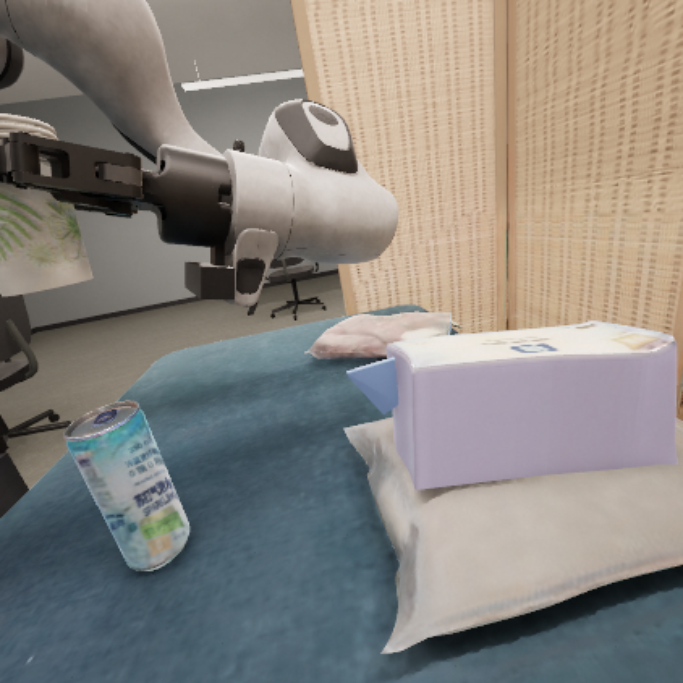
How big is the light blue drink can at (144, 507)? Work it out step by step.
Physical span: about 15.2 cm
Opposite edges: (95, 409), (171, 561)
Span in the image = sqrt((171 - 95)^2 + (561 - 409)^2) = 170 px
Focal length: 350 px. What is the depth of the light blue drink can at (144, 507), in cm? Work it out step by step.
Depth = focal length * physical span / span in the image = 350 * 15.2 / 170 = 31.3 cm
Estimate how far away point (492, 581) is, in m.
0.220
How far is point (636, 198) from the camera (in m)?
0.629
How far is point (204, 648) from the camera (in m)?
0.246
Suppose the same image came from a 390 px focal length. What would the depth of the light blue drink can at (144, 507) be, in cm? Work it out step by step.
Depth = focal length * physical span / span in the image = 390 * 15.2 / 170 = 34.9 cm
